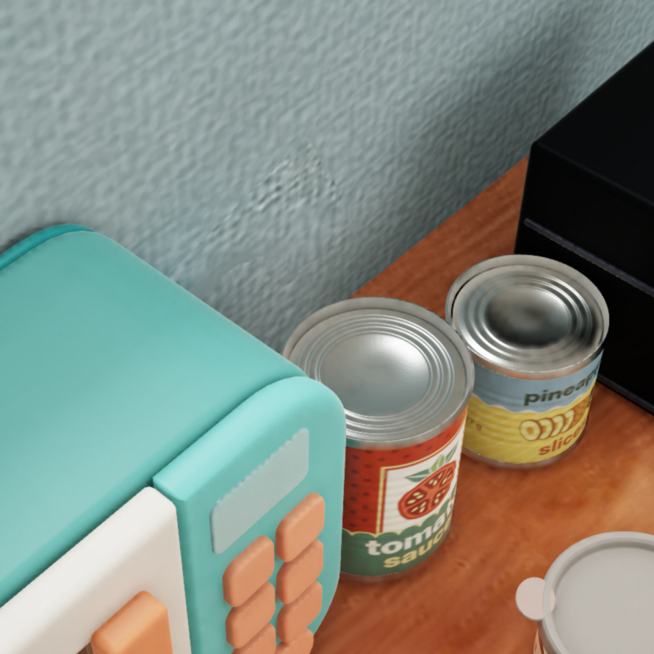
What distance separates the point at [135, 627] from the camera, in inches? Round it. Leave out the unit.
15
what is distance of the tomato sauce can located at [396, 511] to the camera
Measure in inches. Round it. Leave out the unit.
20
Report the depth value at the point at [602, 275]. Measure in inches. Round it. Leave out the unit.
22
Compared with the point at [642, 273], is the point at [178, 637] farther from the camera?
no
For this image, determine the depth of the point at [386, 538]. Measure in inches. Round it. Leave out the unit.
20
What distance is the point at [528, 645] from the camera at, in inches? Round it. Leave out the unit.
20
